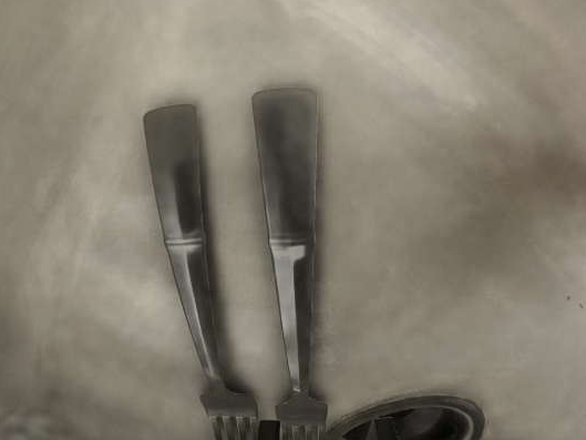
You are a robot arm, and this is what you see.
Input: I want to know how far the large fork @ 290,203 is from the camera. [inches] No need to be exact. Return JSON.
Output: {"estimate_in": 4}
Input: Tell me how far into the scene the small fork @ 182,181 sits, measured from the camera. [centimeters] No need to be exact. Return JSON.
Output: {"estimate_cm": 10}
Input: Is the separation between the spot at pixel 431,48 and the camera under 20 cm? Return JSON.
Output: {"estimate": true}
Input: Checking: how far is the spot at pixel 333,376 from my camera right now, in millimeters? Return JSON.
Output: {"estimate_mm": 132}
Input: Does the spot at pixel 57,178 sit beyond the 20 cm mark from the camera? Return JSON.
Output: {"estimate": false}
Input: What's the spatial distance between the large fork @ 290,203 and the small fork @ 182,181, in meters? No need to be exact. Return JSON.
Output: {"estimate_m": 0.04}
